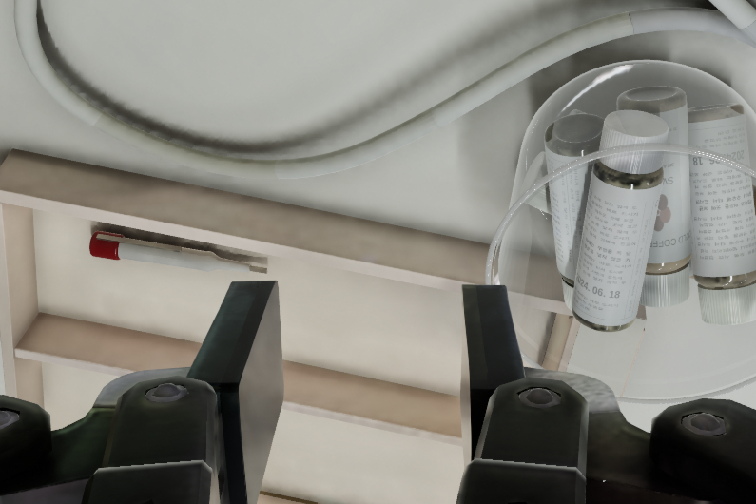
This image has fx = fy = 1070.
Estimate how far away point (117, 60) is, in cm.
42.4
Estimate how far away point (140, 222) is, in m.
0.440
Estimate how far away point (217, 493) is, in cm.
11.6
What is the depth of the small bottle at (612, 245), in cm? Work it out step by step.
Real size ≈ 2.4 cm
Opposite edges: (581, 241), (649, 251)
Size in the image = √((649 − 581)² + (251 − 241)²) = 69 px
Distance from the camera = focal length × real size / size in the image = 1070 × 2.4 / 69 = 37.2 cm
